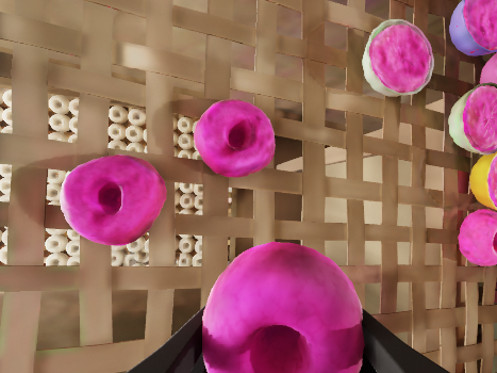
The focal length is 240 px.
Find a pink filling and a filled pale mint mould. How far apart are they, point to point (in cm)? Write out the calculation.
Pink filling: at (483, 104), depth ~ 22.5 cm
Filled pale mint mould: at (371, 76), depth ~ 20.5 cm
Gap across the image ~ 11.1 cm
Depth gap = 22.5 - 20.5 = 2.0 cm
Total distance = sqrt(gap across the image**2 + depth gap**2) = sqrt(11.1**2 + 2.0**2) = 11.3 cm
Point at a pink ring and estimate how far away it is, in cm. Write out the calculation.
Location: (99, 193)
Edge pixels: (112, 155), (112, 244)
Span in pixels = 244 - 155 = 89 px
Actual span ~ 5.7 cm
Distance from the camera = focal length * actual span / span in pixels = 240 * 5.7 / 89 = 15.4 cm
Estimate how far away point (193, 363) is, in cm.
7.3
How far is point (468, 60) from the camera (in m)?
0.263
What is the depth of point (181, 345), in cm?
6.8
